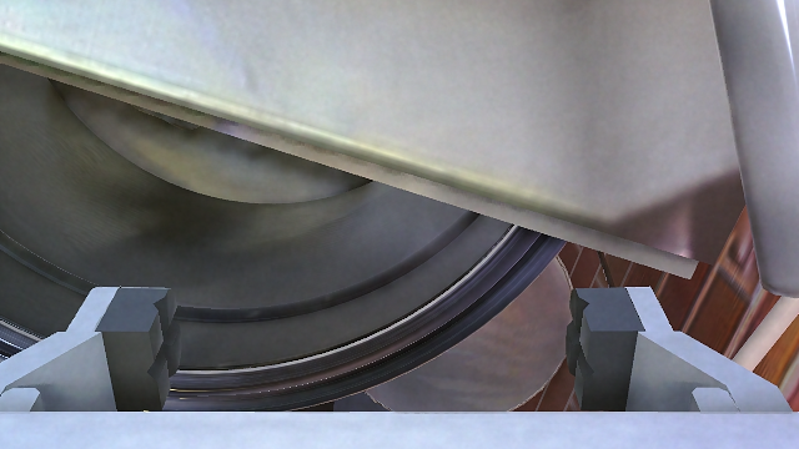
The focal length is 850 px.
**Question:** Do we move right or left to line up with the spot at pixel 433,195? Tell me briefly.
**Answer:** Right!

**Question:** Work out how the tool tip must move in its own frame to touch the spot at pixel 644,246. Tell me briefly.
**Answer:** Move 14.7cm to the right, 14.5cm down and 28.7cm forward.

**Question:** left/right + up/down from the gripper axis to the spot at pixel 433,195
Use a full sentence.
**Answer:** It's 2.4cm to the right and 11.4cm down in the gripper's frame.

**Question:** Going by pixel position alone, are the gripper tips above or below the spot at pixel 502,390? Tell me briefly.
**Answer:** The gripper tips appear above the spot at pixel 502,390 in the image.

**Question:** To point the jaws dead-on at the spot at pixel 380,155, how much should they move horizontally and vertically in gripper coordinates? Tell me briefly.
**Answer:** Move the gripper 0.5cm to the left and 8.5cm down.

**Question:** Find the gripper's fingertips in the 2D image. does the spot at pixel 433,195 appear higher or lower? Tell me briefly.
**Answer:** The spot at pixel 433,195 is higher in the 2D image.

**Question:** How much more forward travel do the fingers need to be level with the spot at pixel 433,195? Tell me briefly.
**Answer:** Around 29.0cm to go.

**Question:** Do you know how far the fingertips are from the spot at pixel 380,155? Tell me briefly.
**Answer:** Around 29.2cm, I'd say.

